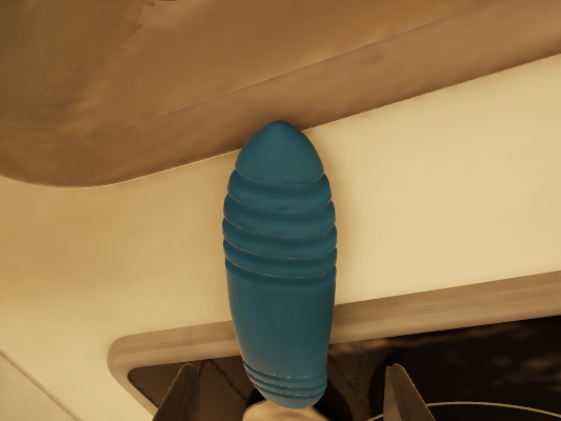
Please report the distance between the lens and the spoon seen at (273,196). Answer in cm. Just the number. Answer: 12.1
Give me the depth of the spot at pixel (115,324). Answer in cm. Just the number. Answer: 18.8
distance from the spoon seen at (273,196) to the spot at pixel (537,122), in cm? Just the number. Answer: 4.7
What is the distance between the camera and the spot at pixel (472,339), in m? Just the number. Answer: 0.153
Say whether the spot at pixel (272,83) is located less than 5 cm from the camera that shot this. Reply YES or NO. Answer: NO.
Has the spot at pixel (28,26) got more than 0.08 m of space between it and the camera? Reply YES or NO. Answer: YES.
